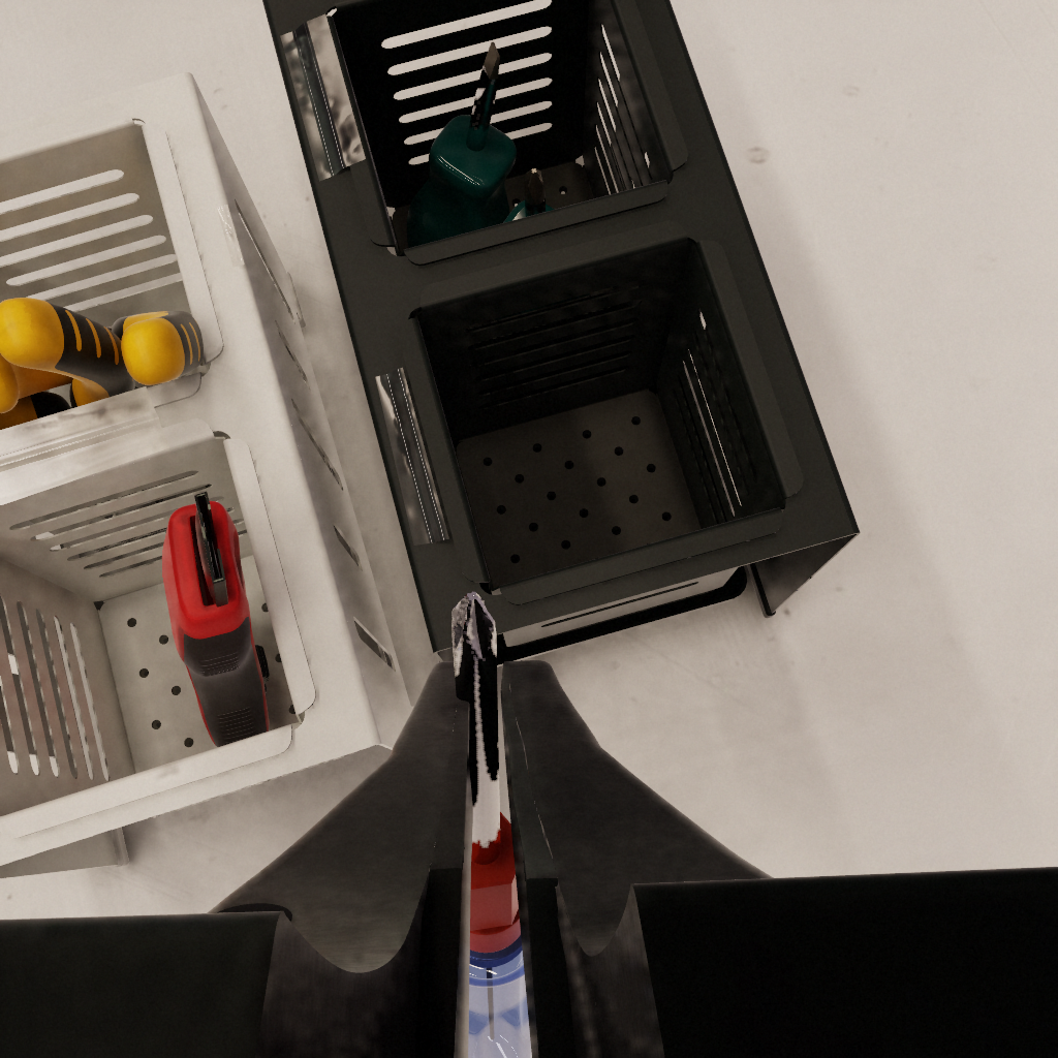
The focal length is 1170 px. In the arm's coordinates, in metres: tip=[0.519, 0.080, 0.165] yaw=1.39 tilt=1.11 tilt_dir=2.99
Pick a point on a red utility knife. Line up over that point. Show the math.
Red utility knife: at (195, 583)
Where the gripper would land: (527, 757)
Gap right in the picture: about -0.066 m
Gap up in the picture: about 0.033 m
Picture right, in the arm's axes = (cos(yaw), sin(yaw)) = (cos(1.39), sin(1.39)) = (0.180, 0.984)
Picture up, in the arm's axes = (-sin(yaw), cos(yaw)) = (-0.984, 0.180)
Move = gap right * picture right + gap up * picture up = -0.066 * (0.180, 0.984) + 0.033 * (-0.984, 0.180) = (-0.044, -0.059) m
Goal = tip + move = (0.519, 0.080) + (-0.044, -0.059) = (0.475, 0.021) m
Length of the move = sqrt((-0.044)^2 + (-0.059)^2) = 0.074 m
Lined up already (within 0.02 m)? 0.074 >= 0.02, so no
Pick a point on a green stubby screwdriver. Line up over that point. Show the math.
Green stubby screwdriver: at (444, 200)
Where the gripper would land: (527, 757)
Gap right in the picture: about -0.018 m
Gap up in the picture: about 0.175 m
Picture right, in the arm's axes = (cos(yaw), sin(yaw)) = (cos(1.39), sin(1.39)) = (0.180, 0.984)
Picture up, in the arm's axes = (-sin(yaw), cos(yaw)) = (-0.984, 0.180)
Move = gap right * picture right + gap up * picture up = -0.018 * (0.180, 0.984) + 0.175 * (-0.984, 0.180) = (-0.175, 0.014) m
Goal = tip + move = (0.519, 0.080) + (-0.175, 0.014) = (0.344, 0.094) m
Length of the move = sqrt((-0.175)^2 + 0.014^2) = 0.176 m
Lined up already (within 0.02 m)? 0.176 >= 0.02, so no
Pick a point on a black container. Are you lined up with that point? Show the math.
Black container: at (556, 525)
Where the gripper would land: (527, 757)
Gap right in the picture: about 0.013 m
Gap up in the picture: about 0.078 m
Picture right, in the arm's axes = (cos(yaw), sin(yaw)) = (cos(1.39), sin(1.39)) = (0.180, 0.984)
Picture up, in the arm's axes = (-sin(yaw), cos(yaw)) = (-0.984, 0.180)
Move = gap right * picture right + gap up * picture up = 0.013 * (0.180, 0.984) + 0.078 * (-0.984, 0.180) = (-0.074, 0.027) m
Goal = tip + move = (0.519, 0.080) + (-0.074, 0.027) = (0.445, 0.107) m
Length of the move = sqrt((-0.074)^2 + 0.027^2) = 0.079 m
Lined up (within 0.02 m)? 0.079 >= 0.02, so no
